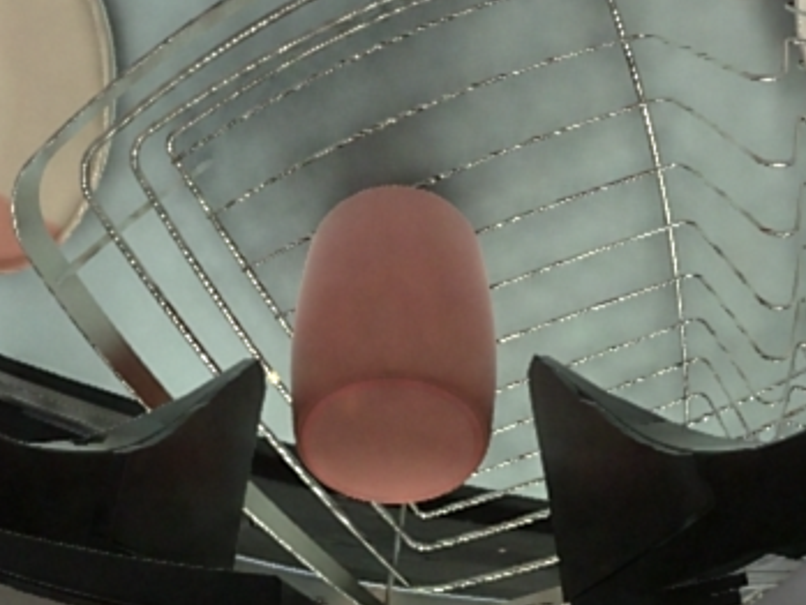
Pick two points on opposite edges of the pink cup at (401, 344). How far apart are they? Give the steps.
True size: about 6.1 cm
Edge pixels: (291, 344), (495, 344)
Size in pixels = 495 - 291 = 204 px
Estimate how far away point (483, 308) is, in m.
0.150
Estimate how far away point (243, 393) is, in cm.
13.4
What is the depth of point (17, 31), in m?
0.154
